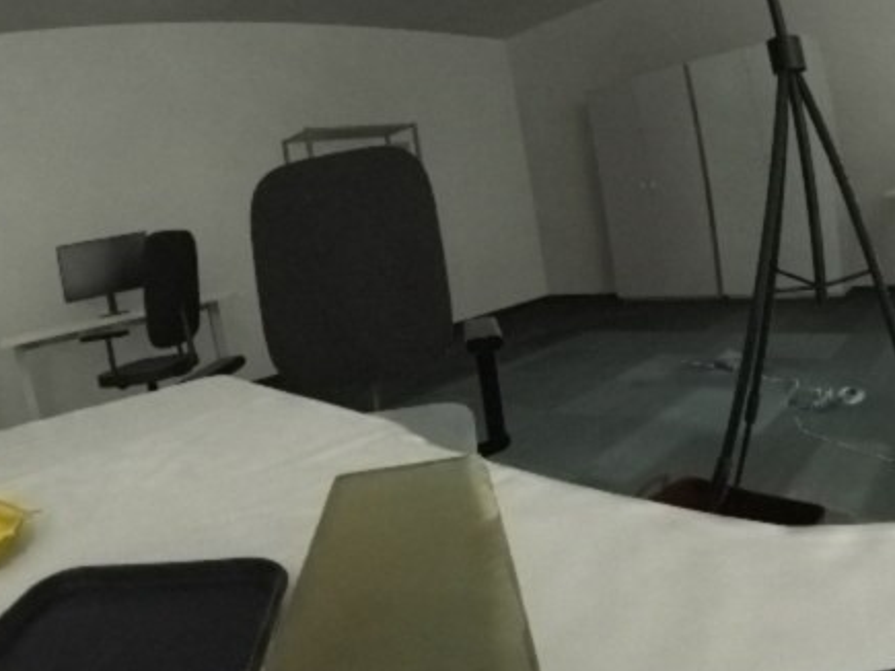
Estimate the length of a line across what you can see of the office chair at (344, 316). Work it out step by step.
Real size ~ 45.6 cm
Edge pixels: (263, 331), (450, 298)
Apparent size = sqrt((450 - 263)**2 + (331 - 298)**2) = 190 px
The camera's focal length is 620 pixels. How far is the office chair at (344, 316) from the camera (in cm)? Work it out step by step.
Depth = focal length * real size / apparent size = 620 * 45.6 / 190 = 148.8 cm
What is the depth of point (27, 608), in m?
0.246
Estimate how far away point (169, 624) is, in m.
0.244
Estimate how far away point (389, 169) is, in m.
1.448
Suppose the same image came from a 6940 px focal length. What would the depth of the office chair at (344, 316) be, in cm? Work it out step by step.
Depth = focal length * real size / apparent size = 6940 * 45.6 / 190 = 1665.6 cm
